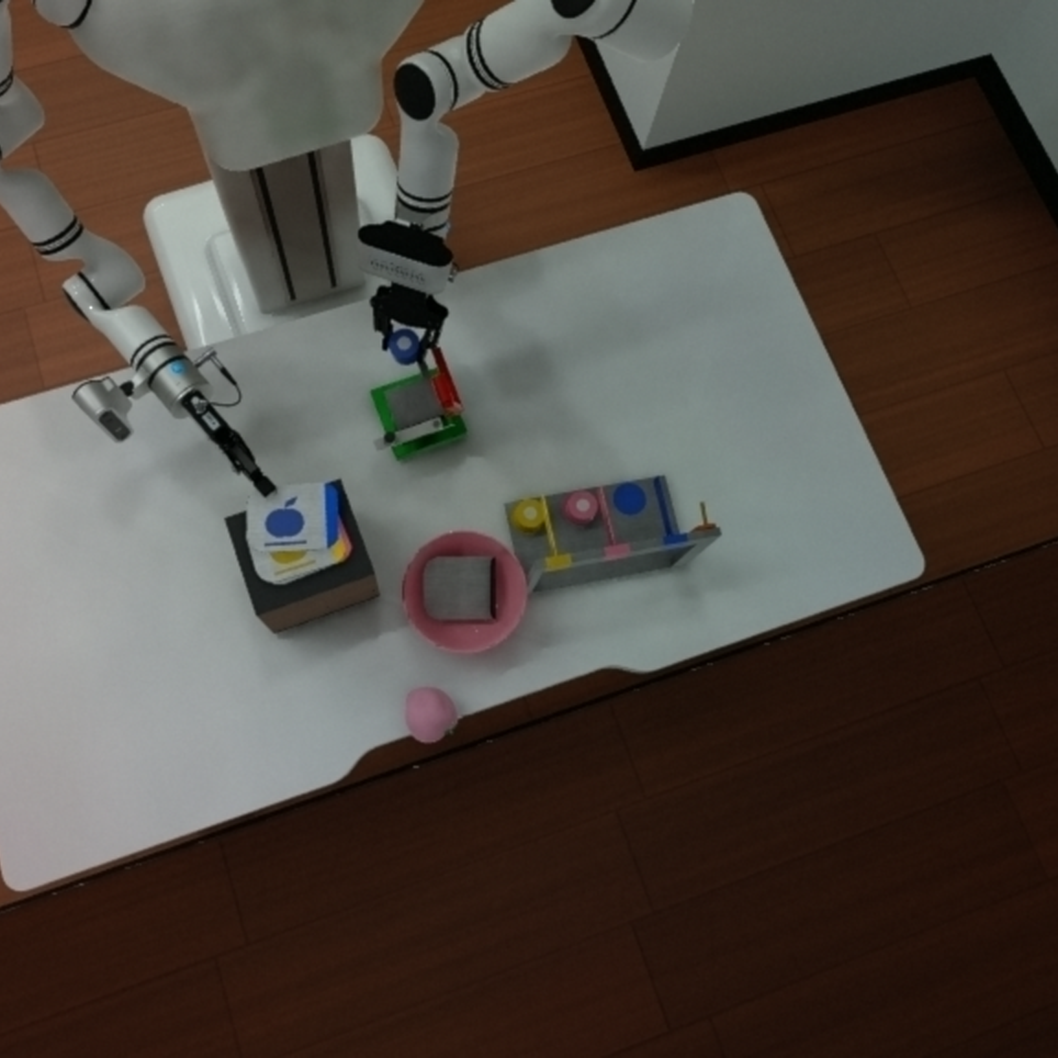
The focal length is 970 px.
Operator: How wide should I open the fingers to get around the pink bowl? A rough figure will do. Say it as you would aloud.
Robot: Six inches.
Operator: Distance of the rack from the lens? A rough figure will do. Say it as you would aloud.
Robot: Forty-nine inches.
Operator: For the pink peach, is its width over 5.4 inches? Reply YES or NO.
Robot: NO.
